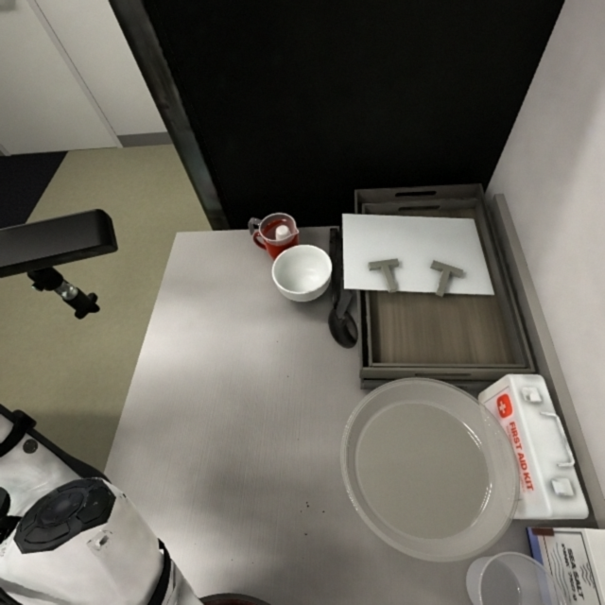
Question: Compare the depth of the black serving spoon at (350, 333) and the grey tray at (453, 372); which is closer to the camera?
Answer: the grey tray

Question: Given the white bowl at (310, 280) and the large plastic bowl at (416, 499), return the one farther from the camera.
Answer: the white bowl

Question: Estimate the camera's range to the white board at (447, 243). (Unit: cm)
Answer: 78.9 centimetres

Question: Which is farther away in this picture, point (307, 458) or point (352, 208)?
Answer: point (352, 208)

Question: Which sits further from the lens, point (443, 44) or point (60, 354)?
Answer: point (60, 354)

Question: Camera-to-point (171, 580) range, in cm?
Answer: 35.1 centimetres

